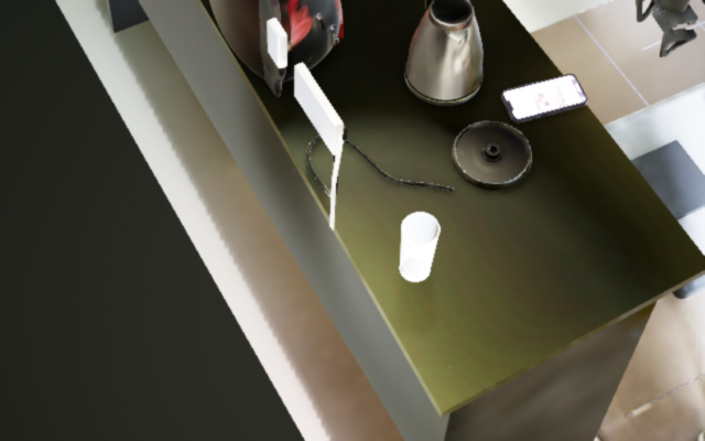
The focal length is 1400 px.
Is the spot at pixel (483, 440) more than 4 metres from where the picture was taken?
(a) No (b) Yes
(a)
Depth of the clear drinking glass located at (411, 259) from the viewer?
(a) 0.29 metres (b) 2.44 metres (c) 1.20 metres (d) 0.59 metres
(b)
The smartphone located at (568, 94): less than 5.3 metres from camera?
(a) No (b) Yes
(b)
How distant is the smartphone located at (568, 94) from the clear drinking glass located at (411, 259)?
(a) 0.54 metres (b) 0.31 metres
(a)
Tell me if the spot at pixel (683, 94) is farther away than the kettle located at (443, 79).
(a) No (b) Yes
(b)
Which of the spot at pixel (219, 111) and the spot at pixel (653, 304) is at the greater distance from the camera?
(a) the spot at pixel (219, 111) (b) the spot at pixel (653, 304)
(a)
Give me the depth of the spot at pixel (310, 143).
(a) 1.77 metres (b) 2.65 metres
(b)
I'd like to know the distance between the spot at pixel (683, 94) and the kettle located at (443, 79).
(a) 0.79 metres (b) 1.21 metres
(b)
